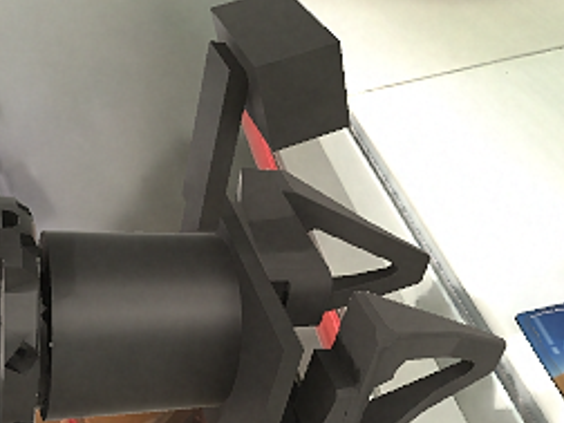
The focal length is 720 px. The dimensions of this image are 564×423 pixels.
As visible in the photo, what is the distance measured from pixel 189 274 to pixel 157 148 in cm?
162.1

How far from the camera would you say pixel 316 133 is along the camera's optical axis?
0.618 ft

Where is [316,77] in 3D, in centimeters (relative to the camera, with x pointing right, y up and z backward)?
(0.9, 3.3, -18.0)

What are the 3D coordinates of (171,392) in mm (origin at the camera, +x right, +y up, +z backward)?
(-33, -54, -212)

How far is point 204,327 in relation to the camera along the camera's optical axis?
20.9 centimetres

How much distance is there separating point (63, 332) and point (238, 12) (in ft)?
0.322

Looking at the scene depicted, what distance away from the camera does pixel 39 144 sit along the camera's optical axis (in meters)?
1.740

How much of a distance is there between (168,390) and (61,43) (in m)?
1.544

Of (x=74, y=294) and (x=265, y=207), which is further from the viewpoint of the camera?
(x=265, y=207)

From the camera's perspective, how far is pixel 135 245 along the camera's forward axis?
21.7 centimetres

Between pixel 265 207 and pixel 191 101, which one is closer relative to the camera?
pixel 265 207

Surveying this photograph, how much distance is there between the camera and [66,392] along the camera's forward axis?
198 mm

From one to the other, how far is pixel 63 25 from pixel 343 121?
1.547 metres

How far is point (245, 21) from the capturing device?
0.195 meters

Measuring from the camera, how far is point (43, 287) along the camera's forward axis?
24.5 cm

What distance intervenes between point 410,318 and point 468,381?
5.4 centimetres

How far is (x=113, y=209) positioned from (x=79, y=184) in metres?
0.106

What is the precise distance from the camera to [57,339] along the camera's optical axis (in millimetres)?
193

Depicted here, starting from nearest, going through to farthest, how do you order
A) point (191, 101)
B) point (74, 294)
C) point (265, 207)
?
point (74, 294)
point (265, 207)
point (191, 101)

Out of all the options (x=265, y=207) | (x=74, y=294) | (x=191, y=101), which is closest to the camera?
(x=74, y=294)

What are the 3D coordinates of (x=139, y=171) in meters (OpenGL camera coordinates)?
(-0.352, 0.098, -1.824)

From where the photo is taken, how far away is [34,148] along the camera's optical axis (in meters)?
1.744
